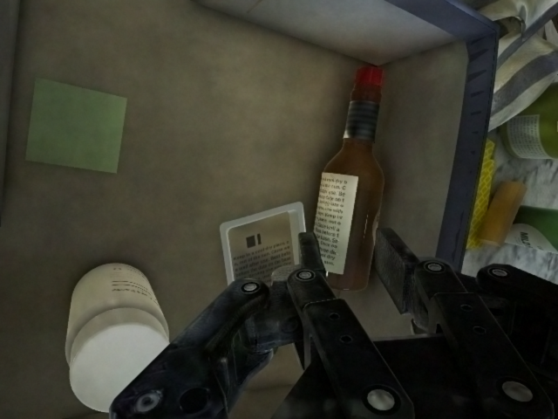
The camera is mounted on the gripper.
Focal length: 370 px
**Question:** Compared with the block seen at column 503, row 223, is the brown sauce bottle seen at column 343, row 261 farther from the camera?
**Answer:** no

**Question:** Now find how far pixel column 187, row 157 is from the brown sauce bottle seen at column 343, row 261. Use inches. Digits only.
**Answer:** 5.6

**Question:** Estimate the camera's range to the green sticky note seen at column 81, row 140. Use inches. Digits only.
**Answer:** 9.5

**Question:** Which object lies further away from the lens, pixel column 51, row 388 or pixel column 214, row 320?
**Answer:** pixel column 51, row 388

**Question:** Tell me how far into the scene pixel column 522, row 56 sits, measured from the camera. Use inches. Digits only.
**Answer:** 14.0

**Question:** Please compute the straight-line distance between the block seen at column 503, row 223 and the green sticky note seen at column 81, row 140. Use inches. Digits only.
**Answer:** 16.4

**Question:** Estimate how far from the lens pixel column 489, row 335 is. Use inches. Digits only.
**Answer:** 3.4

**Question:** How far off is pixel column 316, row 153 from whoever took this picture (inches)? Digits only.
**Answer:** 12.7

